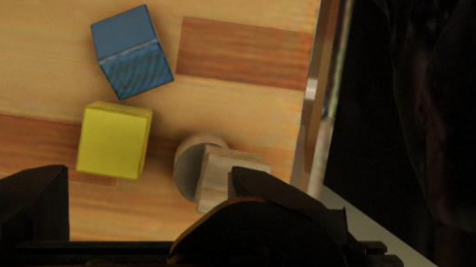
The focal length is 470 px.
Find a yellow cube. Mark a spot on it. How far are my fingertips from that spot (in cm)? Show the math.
Where the fingertips would meet: at (148, 199), depth: about 13.1 cm
Yellow cube: at (123, 152), depth: about 20.4 cm
Ahead = object depth - fingertip depth = 20.4 - 13.1 = 7.3 cm
Right of the fingertips: about -1.6 cm
Down from the fingertips: about -0.9 cm
Total distance = sqrt(ahead^2 + right^2 + down^2) = sqrt(7.3^2 + (-1.6)^2 + (-0.9)^2) = 7.5 cm
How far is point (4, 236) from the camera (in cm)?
8.6
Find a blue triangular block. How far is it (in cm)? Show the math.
Pixel: (133, 41)
Opposite edges: (114, 14), (144, 92)
Apparent size = sqrt((144 - 114)^2 + (92 - 14)^2) = 84 px
Physical size: about 3.9 cm
Distance = focal length * physical size / apparent size = 470 * 3.9 / 84 = 21.8 cm
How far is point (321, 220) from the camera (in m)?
0.080
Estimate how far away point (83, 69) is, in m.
0.229
